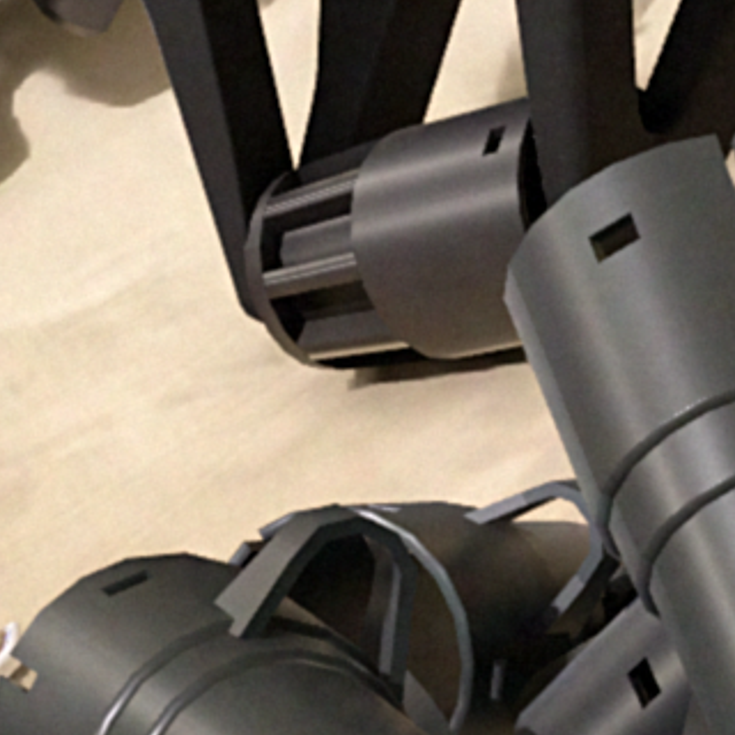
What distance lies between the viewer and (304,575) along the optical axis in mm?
491

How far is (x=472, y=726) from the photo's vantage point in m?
0.47

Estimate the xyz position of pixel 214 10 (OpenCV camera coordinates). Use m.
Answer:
(-0.016, -0.037, 0.605)

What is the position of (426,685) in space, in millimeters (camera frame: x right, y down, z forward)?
(5, 27, 508)

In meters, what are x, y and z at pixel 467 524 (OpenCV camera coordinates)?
(0.008, 0.013, 0.485)

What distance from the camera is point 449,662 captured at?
51.3 cm

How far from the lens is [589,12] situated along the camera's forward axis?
576 millimetres

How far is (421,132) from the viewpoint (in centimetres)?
59.3

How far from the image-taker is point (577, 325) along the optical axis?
395mm

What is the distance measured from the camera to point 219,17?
605 millimetres

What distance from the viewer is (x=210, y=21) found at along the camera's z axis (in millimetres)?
604

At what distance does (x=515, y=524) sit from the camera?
0.50m
